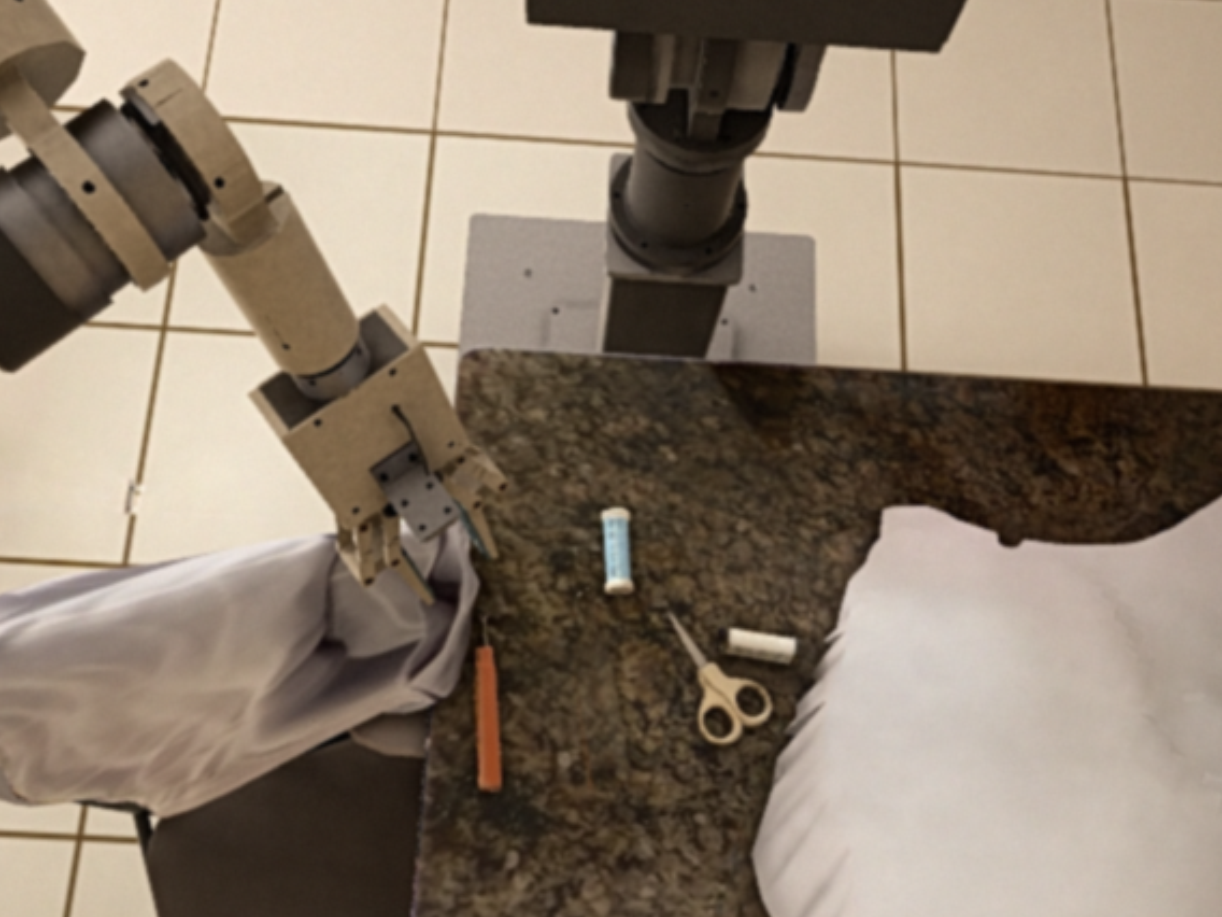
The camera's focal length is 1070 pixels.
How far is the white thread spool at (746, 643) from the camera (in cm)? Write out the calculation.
True span ≈ 6.1 cm
Edges: (716, 639), (799, 652)
Apparent span = √((799 − 716)² + (652 − 639)²) = 84 px
Distance from the camera = focal length × true span / apparent span = 1070 × 6.1 / 84 = 77.7 cm
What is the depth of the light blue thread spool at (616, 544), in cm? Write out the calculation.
True span ≈ 6.3 cm
Edges: (615, 508), (618, 593)
Apparent span = √((618 − 615)² + (593 − 508)²) = 85 px
Distance from the camera = focal length × true span / apparent span = 1070 × 6.3 / 85 = 79.3 cm
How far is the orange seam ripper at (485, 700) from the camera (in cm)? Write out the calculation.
True span ≈ 12.2 cm
Edges: (482, 620), (490, 789)
Apparent span = √((490 − 482)² + (789 − 620)²) = 169 px
Distance from the camera = focal length × true span / apparent span = 1070 × 12.2 / 169 = 77.2 cm
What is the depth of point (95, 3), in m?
1.934
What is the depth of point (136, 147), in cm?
37.1
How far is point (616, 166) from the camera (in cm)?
107.1
